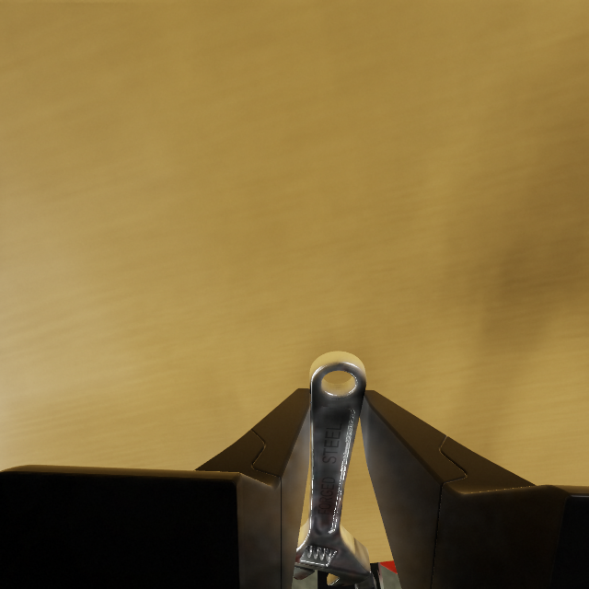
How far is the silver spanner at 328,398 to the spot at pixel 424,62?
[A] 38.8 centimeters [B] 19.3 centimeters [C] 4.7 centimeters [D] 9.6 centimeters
[D]

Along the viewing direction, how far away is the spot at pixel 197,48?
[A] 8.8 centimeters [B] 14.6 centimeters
[A]

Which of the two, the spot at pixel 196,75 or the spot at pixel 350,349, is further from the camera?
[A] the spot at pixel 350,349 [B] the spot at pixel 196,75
[A]

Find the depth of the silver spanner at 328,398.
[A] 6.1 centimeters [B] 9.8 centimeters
[B]

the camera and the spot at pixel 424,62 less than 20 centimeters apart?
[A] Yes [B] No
[A]

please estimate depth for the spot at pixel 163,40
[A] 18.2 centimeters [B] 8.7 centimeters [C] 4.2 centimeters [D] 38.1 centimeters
[B]

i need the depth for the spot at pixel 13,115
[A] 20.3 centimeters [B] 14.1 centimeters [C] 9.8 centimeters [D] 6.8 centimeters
[C]

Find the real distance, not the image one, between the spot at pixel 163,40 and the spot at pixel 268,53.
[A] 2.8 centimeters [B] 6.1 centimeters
[A]

